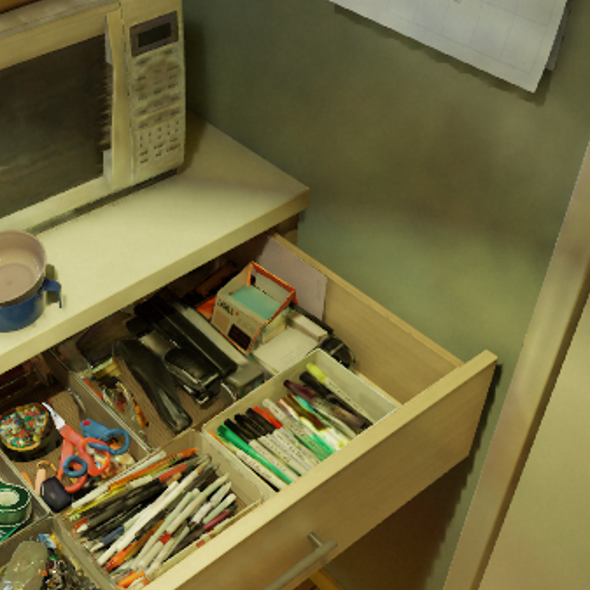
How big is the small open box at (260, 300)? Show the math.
Physical span ≈ 11.6 cm
Edges: (227, 337), (280, 280)
Span in pixels = √((280 - 227)² + (337 - 280)²) = 78 px
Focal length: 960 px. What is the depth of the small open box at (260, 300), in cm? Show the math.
Depth = focal length × physical span / span in pixels = 960 × 11.6 / 78 = 142.8 cm
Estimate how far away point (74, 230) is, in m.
1.36
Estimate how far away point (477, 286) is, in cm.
122.7
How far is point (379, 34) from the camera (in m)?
1.16
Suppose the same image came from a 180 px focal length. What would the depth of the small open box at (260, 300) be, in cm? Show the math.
Depth = focal length × physical span / span in pixels = 180 × 11.6 / 78 = 26.8 cm
